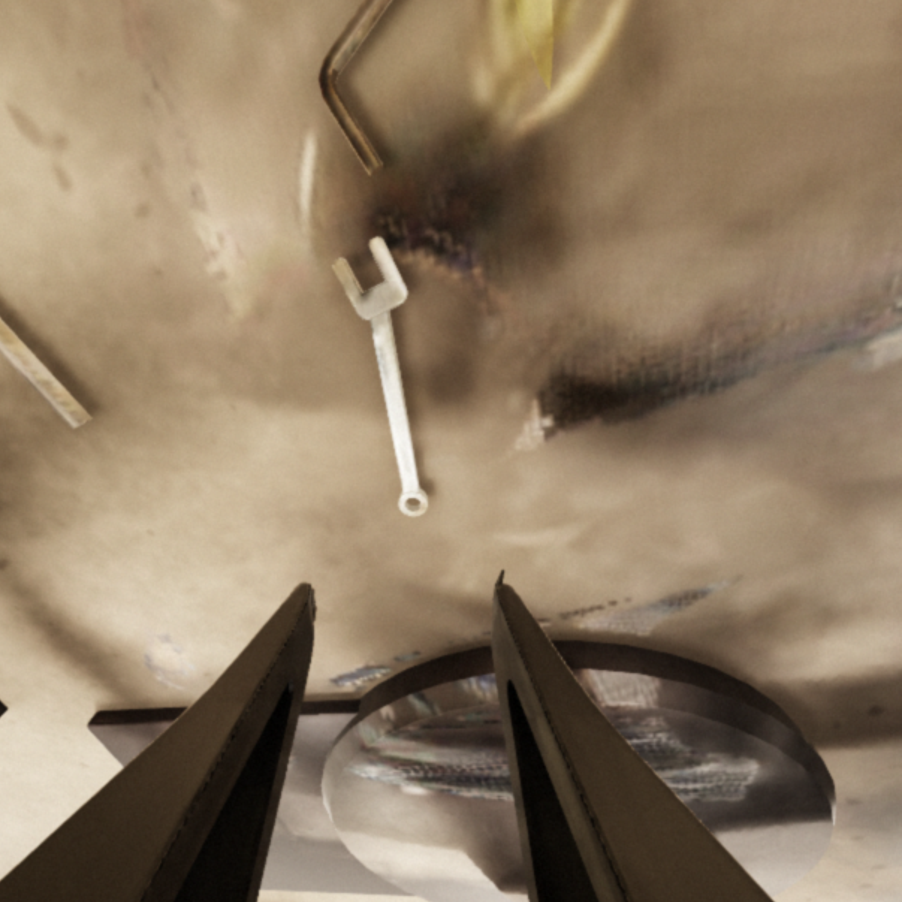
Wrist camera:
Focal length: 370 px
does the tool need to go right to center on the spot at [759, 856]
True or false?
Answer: true
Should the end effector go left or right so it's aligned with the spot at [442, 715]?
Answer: right
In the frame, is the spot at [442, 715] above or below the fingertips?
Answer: below
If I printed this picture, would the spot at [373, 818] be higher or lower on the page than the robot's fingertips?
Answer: lower
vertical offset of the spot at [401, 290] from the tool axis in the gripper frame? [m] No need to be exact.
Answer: 0.07 meters up
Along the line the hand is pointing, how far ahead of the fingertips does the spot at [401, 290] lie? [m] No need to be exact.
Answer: 0.06 meters
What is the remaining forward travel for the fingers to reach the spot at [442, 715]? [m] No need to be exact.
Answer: 0.03 meters
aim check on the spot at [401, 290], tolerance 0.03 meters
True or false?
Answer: false
